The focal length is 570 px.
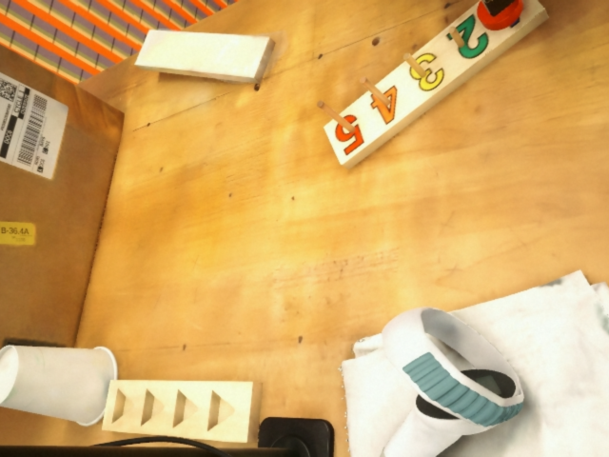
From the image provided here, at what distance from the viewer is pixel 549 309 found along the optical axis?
0.387 metres

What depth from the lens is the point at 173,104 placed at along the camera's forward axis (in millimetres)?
764

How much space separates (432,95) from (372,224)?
0.406ft

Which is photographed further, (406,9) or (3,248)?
(3,248)

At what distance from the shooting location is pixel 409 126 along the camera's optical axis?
20.39 inches

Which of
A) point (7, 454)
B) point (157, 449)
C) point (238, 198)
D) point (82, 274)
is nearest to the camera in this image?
point (7, 454)

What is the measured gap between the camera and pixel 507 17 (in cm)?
46.2

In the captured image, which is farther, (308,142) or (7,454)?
(308,142)

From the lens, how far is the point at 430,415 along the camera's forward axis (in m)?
0.360

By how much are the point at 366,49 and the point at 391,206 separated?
179 mm

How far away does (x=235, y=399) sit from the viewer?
0.525 meters

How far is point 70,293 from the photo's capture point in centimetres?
72.9

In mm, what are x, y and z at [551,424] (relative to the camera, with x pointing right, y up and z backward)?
(159, -126, -364)

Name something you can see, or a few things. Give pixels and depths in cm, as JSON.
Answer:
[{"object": "wooden number board", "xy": [477, 44], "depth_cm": 48.5}, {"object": "white paper cup", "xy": [34, 383], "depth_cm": 59.4}]

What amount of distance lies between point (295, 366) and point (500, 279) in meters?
0.198

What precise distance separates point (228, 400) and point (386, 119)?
0.968 ft

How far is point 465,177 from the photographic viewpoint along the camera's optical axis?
46.7cm

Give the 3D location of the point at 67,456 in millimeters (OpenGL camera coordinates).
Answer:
(-130, -124, -317)
